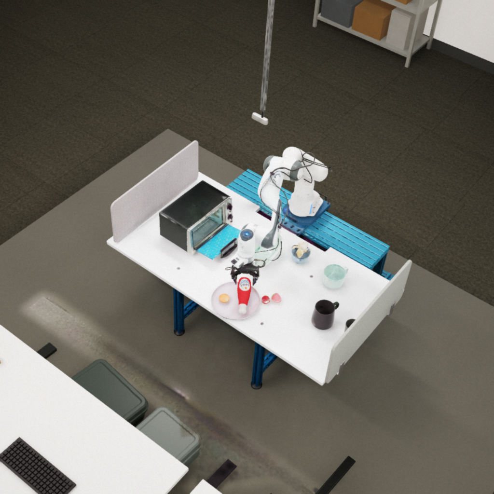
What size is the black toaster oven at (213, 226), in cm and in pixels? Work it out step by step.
True size ≈ 42.3 cm
Endpoints: (173, 201), (235, 241)
Size in pixels = √((235 − 173)² + (241 − 201)²) = 74 px
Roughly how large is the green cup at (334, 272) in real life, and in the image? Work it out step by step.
True size ≈ 14.3 cm
Endpoints: (331, 288), (337, 264)
Size in pixels = √((337 − 331)² + (288 − 264)²) = 25 px
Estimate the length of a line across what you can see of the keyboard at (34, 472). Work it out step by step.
True size ≈ 13.1 cm
Endpoints: (26, 483), (46, 459)
Size in pixels = √((46 − 26)² + (483 − 459)²) = 31 px
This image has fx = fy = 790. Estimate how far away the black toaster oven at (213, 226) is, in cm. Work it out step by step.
Depth = focal length × true size / size in pixels = 790 × 42.3 / 74 = 451.6 cm
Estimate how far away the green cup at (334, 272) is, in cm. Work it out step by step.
Depth = focal length × true size / size in pixels = 790 × 14.3 / 25 = 451.9 cm
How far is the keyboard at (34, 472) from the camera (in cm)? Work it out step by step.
Depth = focal length × true size / size in pixels = 790 × 13.1 / 31 = 333.8 cm
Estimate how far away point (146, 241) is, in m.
4.606
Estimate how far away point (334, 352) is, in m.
3.785
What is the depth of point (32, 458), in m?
3.436
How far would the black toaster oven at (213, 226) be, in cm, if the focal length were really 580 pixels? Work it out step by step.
Depth = focal length × true size / size in pixels = 580 × 42.3 / 74 = 331.5 cm
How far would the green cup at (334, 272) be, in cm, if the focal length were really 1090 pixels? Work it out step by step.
Depth = focal length × true size / size in pixels = 1090 × 14.3 / 25 = 623.5 cm
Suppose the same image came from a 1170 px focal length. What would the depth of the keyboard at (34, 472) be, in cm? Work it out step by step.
Depth = focal length × true size / size in pixels = 1170 × 13.1 / 31 = 494.4 cm
